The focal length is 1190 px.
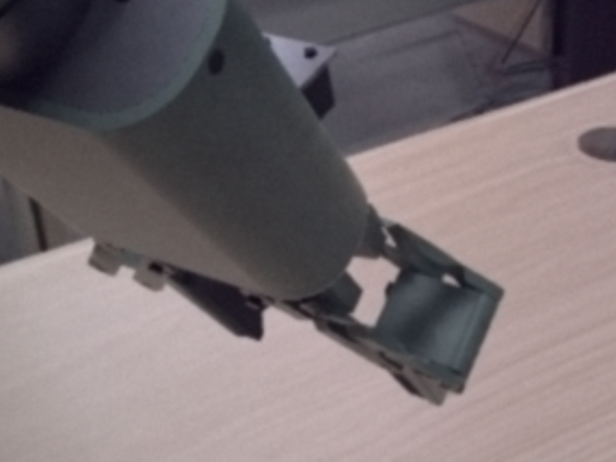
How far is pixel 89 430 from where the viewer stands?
0.535 metres

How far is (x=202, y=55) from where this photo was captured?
9.06 inches

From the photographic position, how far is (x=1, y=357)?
0.587 m

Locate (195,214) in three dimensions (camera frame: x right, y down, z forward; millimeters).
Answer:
(-24, -4, 263)

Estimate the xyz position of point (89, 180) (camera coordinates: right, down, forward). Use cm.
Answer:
(-4.9, -1.1, 27.2)

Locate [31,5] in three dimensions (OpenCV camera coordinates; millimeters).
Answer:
(-53, -43, 234)

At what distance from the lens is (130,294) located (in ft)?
2.061

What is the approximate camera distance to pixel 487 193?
2.301 feet

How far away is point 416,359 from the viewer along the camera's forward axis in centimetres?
32.8

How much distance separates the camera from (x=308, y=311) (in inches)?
13.01

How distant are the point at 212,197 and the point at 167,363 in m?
0.329

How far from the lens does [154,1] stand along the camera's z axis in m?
0.241

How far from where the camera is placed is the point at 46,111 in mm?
239
